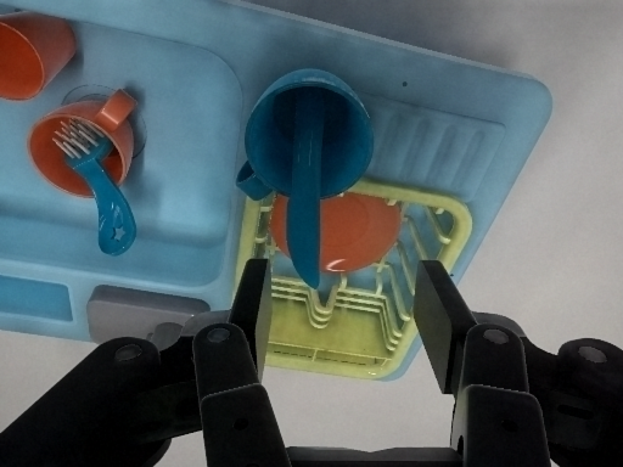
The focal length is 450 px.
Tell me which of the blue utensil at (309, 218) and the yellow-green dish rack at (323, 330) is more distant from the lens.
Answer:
The yellow-green dish rack
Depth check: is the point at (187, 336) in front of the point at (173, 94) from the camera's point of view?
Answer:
Yes
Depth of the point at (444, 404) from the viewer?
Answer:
Approx. 0.58m
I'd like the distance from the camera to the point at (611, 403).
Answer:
Approx. 0.08m
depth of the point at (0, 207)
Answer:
Approx. 0.34m
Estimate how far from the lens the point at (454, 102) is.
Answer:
Approx. 0.23m
